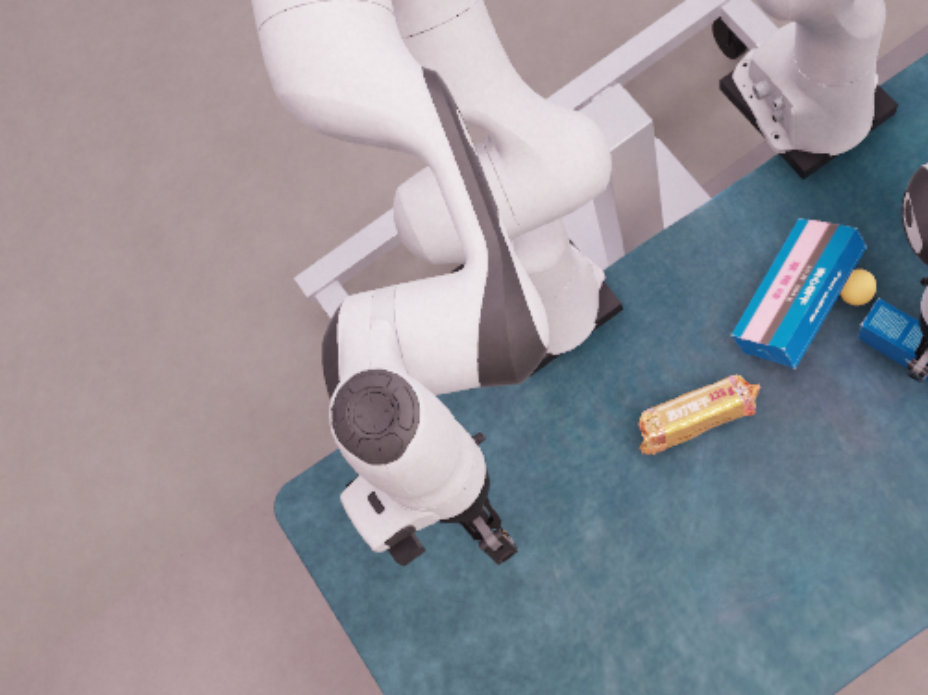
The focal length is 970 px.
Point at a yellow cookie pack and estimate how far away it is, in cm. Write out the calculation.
Pixel: (697, 411)
Opposite edges: (641, 435), (761, 387)
Size in pixels = √((761 − 641)² + (435 − 387)²) = 129 px
Physical size ≈ 17.5 cm
Depth = focal length × physical size ÷ size in pixels = 970 × 17.5 ÷ 129 = 131.6 cm
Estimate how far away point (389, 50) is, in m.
0.754
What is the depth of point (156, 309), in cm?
237.9
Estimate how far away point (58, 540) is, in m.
2.266
